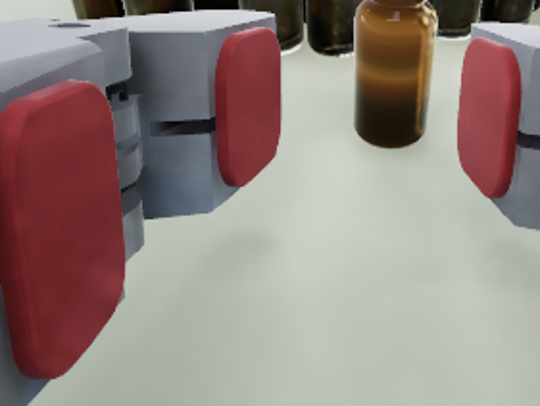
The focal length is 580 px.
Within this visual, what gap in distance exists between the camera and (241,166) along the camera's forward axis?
0.390ft

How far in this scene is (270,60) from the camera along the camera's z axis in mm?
126

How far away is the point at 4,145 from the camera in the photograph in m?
0.058

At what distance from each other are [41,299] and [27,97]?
0.020 m

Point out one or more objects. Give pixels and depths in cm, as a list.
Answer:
- empty amber bottle (389,95): 16.0 cm

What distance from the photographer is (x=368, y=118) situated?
17.0 centimetres

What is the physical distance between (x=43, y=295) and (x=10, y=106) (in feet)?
0.063

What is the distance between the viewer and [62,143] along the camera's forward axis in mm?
66

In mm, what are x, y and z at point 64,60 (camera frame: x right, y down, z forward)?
(-22, -16, 70)

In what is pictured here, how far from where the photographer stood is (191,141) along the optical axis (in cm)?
11.0

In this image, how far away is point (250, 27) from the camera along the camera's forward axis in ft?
0.395

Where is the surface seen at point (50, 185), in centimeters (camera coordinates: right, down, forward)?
(-2.1, -0.2, 6.5)

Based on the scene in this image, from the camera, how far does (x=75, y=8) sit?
0.235 metres
